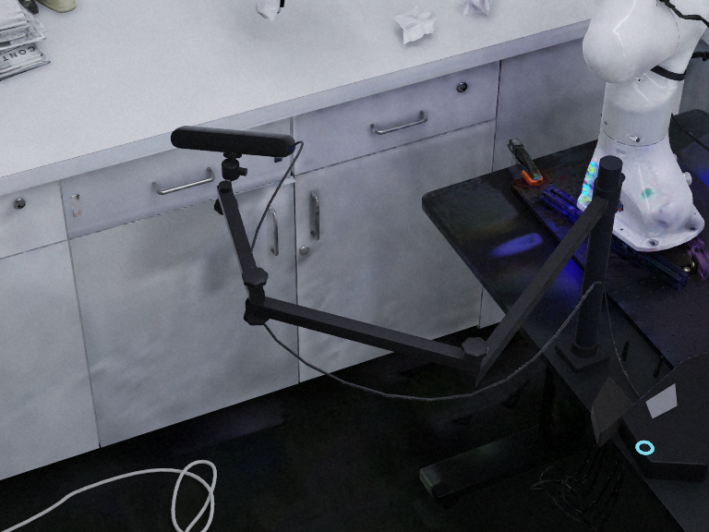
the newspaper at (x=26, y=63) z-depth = 9.6 feet
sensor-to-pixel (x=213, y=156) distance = 9.6 feet
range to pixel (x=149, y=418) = 10.8 feet
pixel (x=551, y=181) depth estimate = 9.5 feet
